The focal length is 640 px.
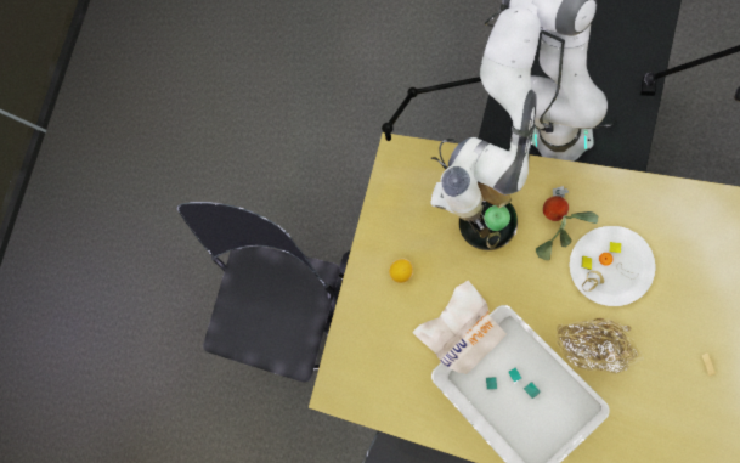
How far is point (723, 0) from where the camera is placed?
282.4 centimetres

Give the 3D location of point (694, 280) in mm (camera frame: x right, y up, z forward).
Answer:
(877, -131, 1720)

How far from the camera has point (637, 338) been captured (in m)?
1.734

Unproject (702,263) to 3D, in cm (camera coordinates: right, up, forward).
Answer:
(90.2, -8.6, 172.2)

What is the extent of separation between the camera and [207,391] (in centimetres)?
322.8

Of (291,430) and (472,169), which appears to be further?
(291,430)

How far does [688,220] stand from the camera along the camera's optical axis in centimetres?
175.7

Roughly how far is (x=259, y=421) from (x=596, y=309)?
6.237 ft

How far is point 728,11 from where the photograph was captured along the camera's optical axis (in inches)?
110.55

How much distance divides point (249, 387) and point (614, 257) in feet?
6.556

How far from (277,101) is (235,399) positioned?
5.145ft

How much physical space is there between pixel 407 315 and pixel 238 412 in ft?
5.107

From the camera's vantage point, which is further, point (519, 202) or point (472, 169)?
point (519, 202)

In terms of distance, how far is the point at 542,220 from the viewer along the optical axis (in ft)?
6.176

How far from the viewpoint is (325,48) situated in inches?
135.05

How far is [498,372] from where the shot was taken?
1.827 metres

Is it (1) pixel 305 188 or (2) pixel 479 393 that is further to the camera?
(1) pixel 305 188

